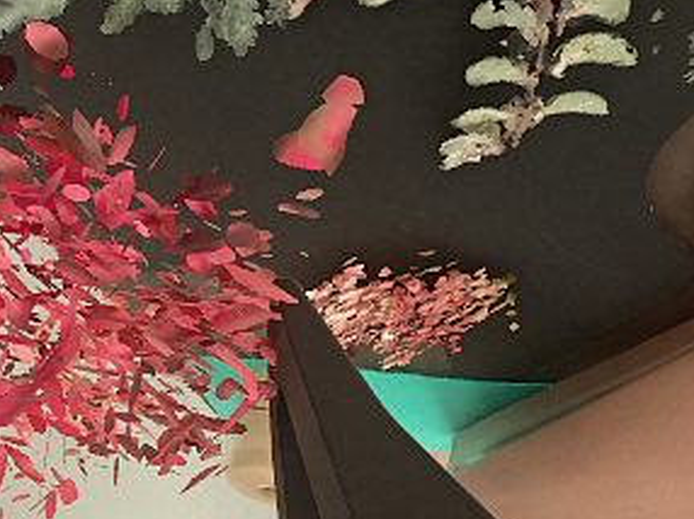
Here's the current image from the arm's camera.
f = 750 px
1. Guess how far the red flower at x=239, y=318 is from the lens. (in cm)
9.9 centimetres from the camera.
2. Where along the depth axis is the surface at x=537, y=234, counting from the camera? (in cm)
About 37.9 centimetres.
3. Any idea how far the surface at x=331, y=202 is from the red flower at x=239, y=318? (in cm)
It comes to 27.7 centimetres.
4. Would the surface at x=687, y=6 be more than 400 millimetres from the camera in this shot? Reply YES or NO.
NO
